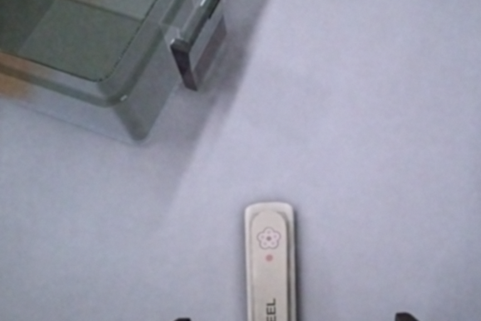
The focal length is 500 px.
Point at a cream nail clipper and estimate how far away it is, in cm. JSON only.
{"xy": [269, 292], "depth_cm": 13.9}
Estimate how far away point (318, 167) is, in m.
0.167
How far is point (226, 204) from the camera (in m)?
0.163
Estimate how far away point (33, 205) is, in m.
0.164
